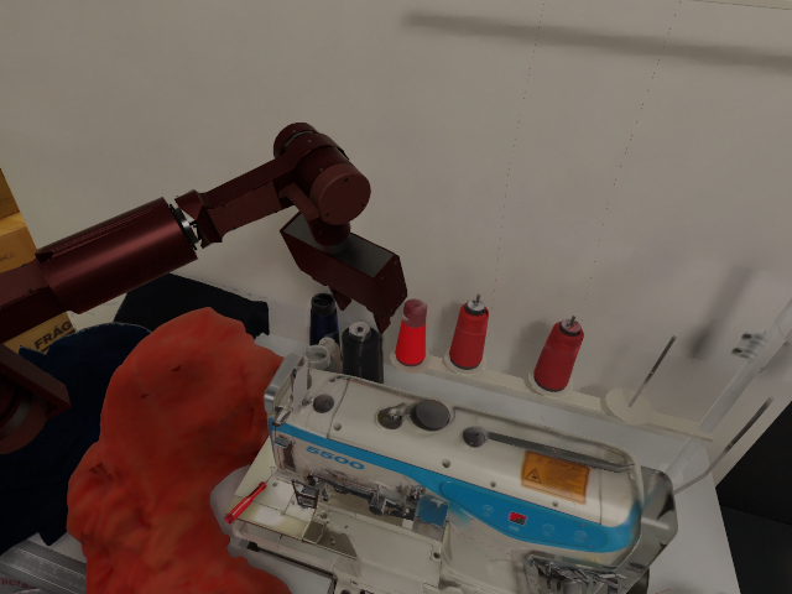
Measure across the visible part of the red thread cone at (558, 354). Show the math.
Physical size ≈ 5.1 cm
Opposite edges: (542, 349), (575, 360)
Size in pixels = sqrt((575 - 542)^2 + (360 - 349)^2) = 35 px
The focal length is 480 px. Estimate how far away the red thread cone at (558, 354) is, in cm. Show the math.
Depth = focal length * physical size / size in pixels = 480 * 5.1 / 35 = 69.9 cm
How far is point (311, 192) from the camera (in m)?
0.42
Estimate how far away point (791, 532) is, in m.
0.89
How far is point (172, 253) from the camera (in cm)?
39.7
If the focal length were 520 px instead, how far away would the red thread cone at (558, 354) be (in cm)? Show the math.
Depth = focal length * physical size / size in pixels = 520 * 5.1 / 35 = 75.8 cm
